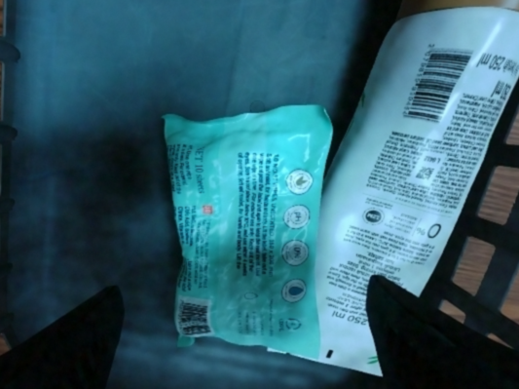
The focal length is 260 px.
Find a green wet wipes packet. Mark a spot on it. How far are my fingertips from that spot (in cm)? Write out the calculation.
Where the fingertips would meet: pixel (240, 297), depth: about 9.3 cm
Green wet wipes packet: pixel (270, 208), depth: about 11.9 cm
Ahead = object depth - fingertip depth = 11.9 - 9.3 = 2.6 cm
Right of the fingertips: about 1.4 cm
Down from the fingertips: about -2.9 cm
Distance = sqrt(ahead^2 + right^2 + down^2) = sqrt(2.6^2 + 1.4^2 + (-2.9)^2) = 4.1 cm
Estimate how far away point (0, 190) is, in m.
0.12
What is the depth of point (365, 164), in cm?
11.3
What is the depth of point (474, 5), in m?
0.08
